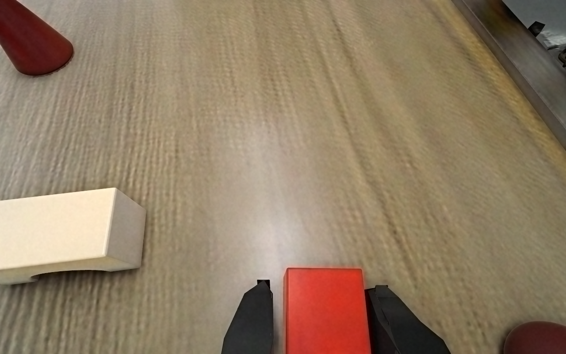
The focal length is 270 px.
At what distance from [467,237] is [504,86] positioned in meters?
0.11

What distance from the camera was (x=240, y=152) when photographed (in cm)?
15.7

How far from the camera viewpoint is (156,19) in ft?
0.70

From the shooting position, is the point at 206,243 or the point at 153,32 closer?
the point at 206,243

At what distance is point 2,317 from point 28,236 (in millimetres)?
47

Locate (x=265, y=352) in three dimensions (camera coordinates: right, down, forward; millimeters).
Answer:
(-5, 51, 78)

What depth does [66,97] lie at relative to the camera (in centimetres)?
17.7

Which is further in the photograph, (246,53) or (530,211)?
(246,53)

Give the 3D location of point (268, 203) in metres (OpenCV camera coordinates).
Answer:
(-0.008, 0.014, 0.143)

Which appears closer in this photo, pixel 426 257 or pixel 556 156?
pixel 426 257

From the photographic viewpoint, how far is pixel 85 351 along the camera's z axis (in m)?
0.11

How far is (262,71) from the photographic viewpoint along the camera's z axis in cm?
18.6

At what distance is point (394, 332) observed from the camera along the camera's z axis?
3.32 inches

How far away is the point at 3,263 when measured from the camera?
102mm

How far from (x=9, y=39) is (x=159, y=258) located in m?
0.17

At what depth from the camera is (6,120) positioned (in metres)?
0.17

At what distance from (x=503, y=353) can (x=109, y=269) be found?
6.79 inches
